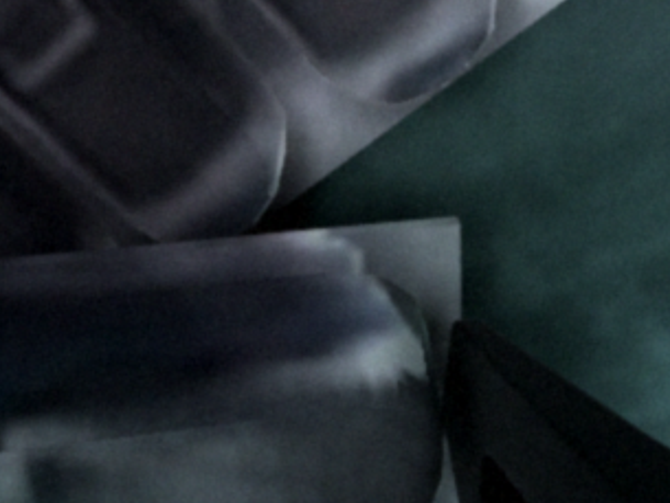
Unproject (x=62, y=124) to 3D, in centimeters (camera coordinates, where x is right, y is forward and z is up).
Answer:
(-3.0, 10.6, 1.4)

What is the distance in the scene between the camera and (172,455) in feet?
0.305

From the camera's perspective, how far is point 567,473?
0.280 feet

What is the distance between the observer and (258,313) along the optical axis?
0.104 meters

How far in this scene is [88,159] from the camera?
10.8cm

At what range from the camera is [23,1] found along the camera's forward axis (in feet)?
0.323

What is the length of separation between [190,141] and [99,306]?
20 mm

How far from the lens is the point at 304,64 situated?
0.361ft

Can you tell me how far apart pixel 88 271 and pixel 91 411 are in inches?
0.59

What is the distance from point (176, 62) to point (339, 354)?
0.112 feet

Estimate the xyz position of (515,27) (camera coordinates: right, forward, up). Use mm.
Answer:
(19, 106, 23)

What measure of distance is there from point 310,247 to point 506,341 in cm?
2.2

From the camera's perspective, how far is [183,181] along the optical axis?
0.109m

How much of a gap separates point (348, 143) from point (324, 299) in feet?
0.064

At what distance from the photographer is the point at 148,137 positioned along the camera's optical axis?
0.349 ft

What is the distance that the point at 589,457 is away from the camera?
82 mm

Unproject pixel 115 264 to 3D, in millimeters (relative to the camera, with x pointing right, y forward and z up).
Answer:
(-22, 100, -1)
